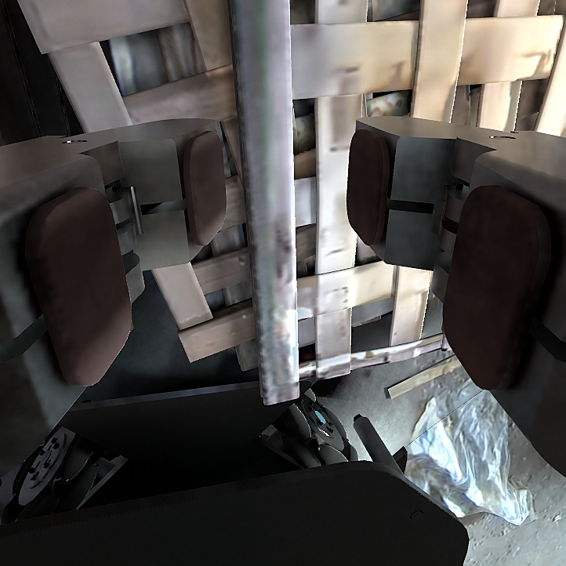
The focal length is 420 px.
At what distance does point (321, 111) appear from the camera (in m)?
0.27

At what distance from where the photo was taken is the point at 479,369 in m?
0.07

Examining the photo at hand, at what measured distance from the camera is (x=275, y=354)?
0.34 m

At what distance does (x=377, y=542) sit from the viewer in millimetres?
377

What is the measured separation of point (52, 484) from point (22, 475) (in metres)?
0.09

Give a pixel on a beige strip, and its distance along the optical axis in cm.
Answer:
(393, 391), 66.4 cm

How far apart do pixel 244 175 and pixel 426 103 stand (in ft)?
0.44

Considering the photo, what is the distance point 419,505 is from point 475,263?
37.5cm

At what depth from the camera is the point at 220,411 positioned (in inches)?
16.76

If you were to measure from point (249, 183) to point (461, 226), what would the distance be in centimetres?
21.0

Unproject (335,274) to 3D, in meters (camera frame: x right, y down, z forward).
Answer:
(0.041, -0.006, 0.325)

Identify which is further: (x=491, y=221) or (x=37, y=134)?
(x=37, y=134)

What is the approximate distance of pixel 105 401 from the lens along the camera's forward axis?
0.40 metres

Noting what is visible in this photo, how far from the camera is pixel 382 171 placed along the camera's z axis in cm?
10.6

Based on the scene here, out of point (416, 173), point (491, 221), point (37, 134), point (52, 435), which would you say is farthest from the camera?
point (52, 435)

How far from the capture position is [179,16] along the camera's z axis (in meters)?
0.24

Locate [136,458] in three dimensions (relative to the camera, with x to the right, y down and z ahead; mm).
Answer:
(-149, 178, 422)

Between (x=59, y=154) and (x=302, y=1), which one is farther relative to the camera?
(x=302, y=1)
